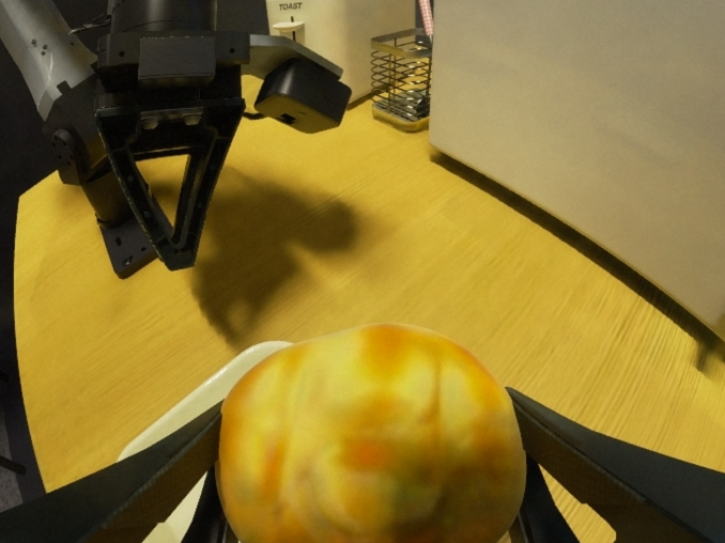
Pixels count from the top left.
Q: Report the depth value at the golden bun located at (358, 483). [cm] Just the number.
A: 5.9
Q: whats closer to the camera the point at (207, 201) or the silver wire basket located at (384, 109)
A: point at (207, 201)
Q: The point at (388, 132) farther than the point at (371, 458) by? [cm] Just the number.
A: 35.2
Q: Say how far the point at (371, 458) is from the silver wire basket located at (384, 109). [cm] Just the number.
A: 45.3
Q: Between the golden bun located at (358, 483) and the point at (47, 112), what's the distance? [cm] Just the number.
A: 35.5
